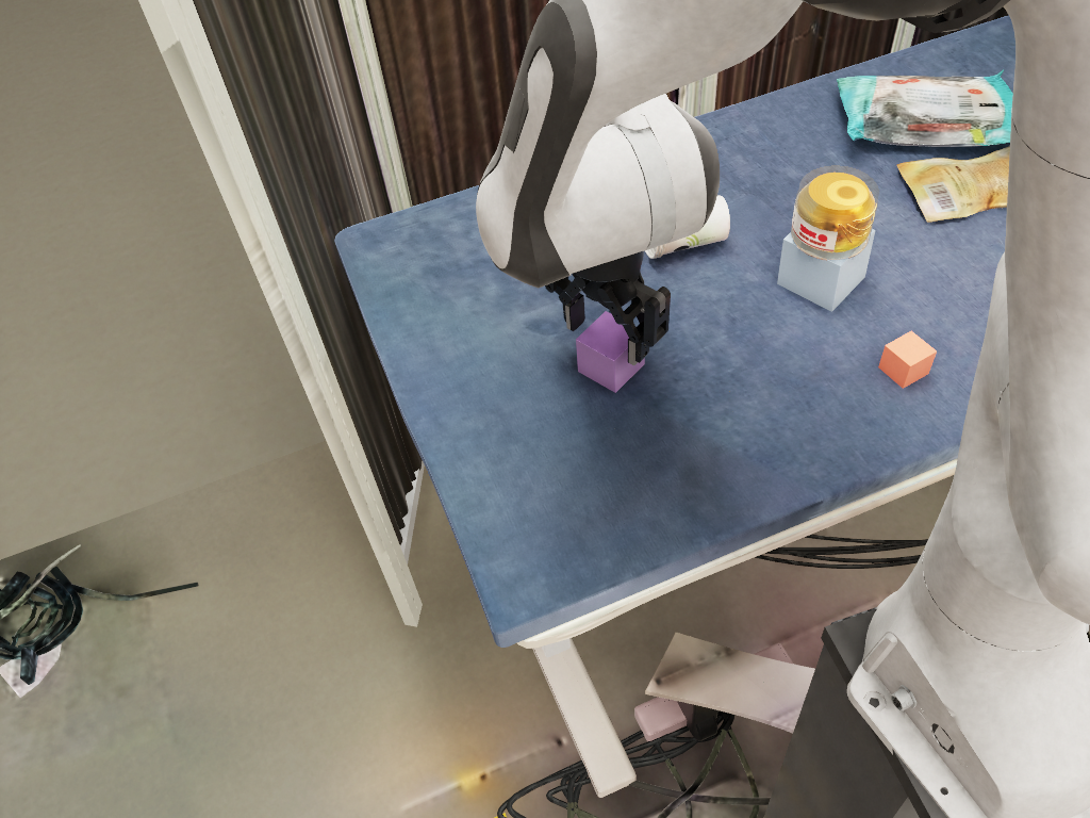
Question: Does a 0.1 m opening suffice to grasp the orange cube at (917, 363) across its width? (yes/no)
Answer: Yes

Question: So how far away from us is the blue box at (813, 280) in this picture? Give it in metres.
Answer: 1.037 m

